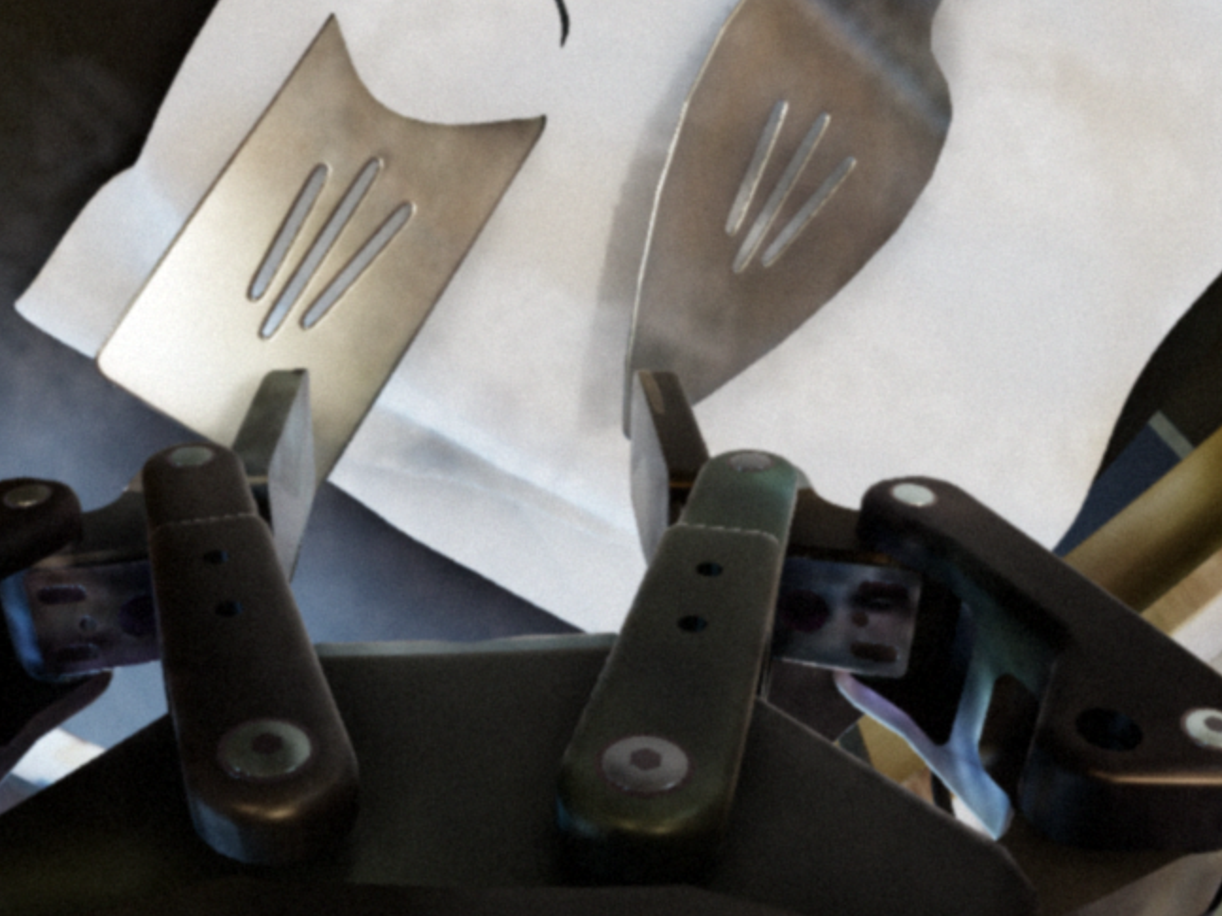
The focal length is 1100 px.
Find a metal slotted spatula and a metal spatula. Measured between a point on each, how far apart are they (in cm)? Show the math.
Metal slotted spatula: at (856, 38), depth: about 23.0 cm
Metal spatula: at (214, 259), depth: about 21.6 cm
Difference across the image: about 14.5 cm
Depth difference = 23.0 - 21.6 = 1.4 cm
Total distance = sqrt(difference across the image^2 + depth difference^2) = sqrt(14.5^2 + 1.4^2) = 14.6 cm
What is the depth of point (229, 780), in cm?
6.7
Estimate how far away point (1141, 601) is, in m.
0.374
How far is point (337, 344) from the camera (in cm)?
22.4
